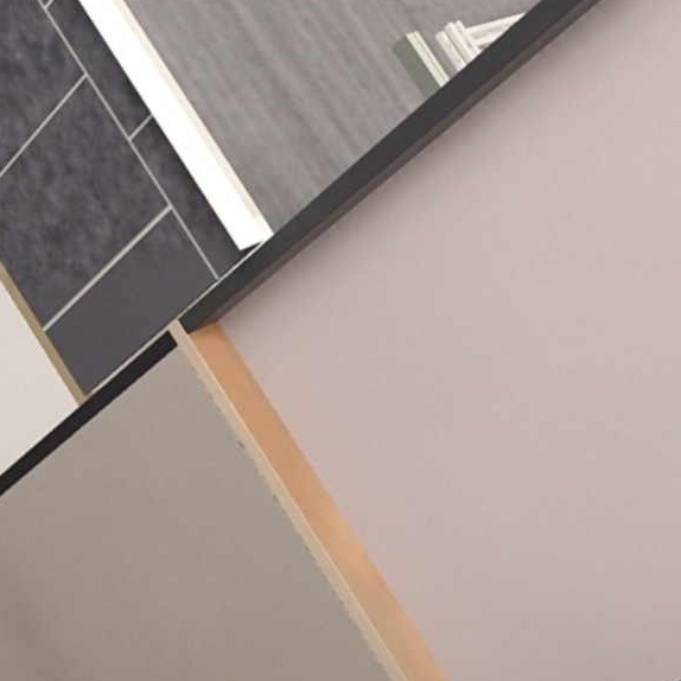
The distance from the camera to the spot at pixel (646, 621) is 79.3 centimeters.
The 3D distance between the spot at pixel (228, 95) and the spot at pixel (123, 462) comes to 111.7 centimeters.
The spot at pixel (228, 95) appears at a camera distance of 200.0 centimeters.
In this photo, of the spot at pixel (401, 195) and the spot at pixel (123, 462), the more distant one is the spot at pixel (123, 462).
